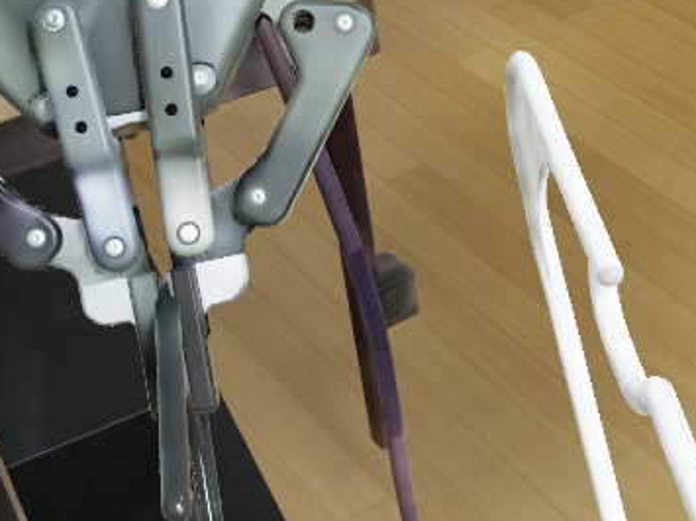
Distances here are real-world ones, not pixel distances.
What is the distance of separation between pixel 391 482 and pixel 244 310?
0.32 meters

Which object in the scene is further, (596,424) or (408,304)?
(408,304)

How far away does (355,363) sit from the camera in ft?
5.10

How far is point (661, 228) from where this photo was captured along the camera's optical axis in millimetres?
1647

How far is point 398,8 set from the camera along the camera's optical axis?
2121mm

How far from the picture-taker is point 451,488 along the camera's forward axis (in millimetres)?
1397

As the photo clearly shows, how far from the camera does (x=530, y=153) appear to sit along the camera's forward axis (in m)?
0.42

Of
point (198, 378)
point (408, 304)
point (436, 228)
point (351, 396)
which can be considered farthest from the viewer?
point (436, 228)

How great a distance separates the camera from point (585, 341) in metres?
1.52

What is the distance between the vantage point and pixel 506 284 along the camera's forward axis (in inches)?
63.51

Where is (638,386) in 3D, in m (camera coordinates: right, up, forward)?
(0.061, -0.027, 0.327)

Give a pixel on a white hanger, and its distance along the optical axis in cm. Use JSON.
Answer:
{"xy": [542, 136], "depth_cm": 38.4}

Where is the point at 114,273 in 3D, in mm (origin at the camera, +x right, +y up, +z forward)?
(-57, -3, 385)

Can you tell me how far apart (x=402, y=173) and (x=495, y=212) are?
0.14 metres

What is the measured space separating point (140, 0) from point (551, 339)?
1.19 metres

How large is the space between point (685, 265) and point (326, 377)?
0.39 metres

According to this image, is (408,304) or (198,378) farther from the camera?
(408,304)

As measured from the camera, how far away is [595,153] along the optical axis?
1.77 m
